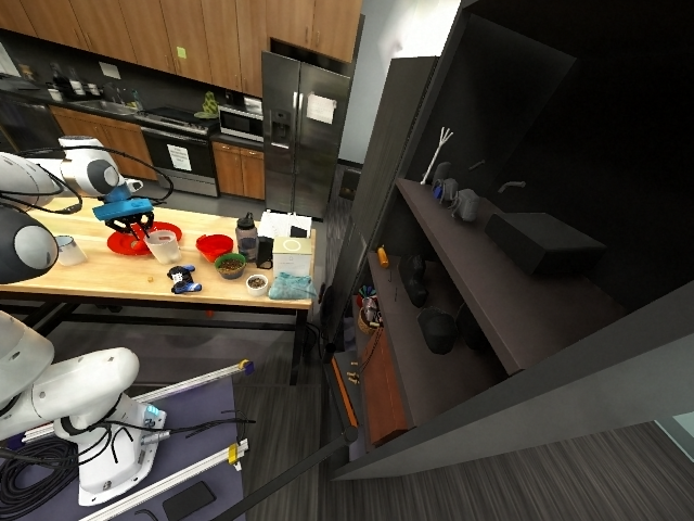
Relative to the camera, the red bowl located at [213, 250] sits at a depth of 40 in.
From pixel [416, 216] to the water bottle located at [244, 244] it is 29 in.
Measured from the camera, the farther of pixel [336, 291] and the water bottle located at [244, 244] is pixel [336, 291].
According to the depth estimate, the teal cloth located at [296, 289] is 36 in from the camera.
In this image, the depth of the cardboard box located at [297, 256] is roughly 36 in.
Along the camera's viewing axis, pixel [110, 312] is 65 in out.
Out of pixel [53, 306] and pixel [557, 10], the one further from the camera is pixel [53, 306].
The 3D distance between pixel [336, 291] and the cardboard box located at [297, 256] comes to 31 in.
